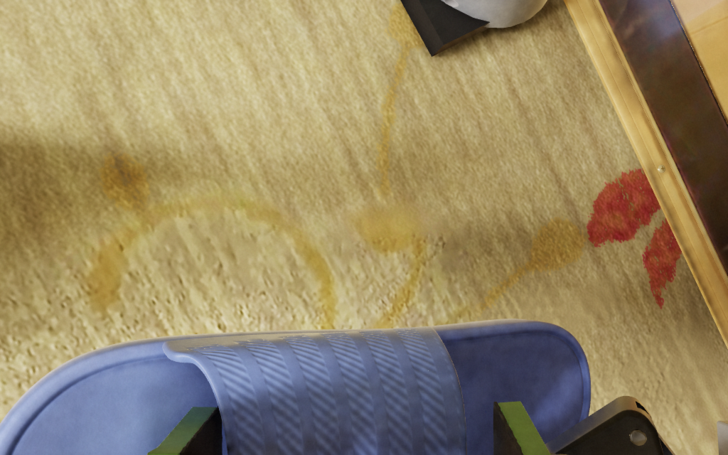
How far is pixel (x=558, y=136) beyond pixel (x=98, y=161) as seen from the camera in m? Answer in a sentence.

Along the optical axis, pixel (x=558, y=136) is offset behind pixel (x=98, y=161) by 0.112 meters.

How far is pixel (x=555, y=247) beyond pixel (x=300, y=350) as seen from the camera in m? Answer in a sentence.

Along the optical axis, pixel (x=555, y=247) is offset behind pixel (x=300, y=350) by 0.298 meters.

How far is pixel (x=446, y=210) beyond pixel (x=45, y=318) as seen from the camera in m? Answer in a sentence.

Along the optical axis, pixel (x=446, y=210) is offset behind pixel (x=45, y=318) by 0.092 meters.

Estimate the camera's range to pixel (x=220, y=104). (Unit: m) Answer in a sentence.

Along the camera's viewing axis, pixel (x=220, y=104) is 0.400 meters out.

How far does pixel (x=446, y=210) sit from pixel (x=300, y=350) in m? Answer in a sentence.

The vector from pixel (x=300, y=350) to pixel (x=446, y=210) has a length of 0.290 meters.

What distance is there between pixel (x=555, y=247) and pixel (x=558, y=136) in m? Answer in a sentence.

A straight line from pixel (x=555, y=247) to pixel (x=558, y=136) would be 0.097 meters long.

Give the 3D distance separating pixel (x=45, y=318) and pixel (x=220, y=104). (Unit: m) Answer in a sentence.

The distance of pixel (x=45, y=318) from pixel (x=220, y=104) is about 0.183 meters.

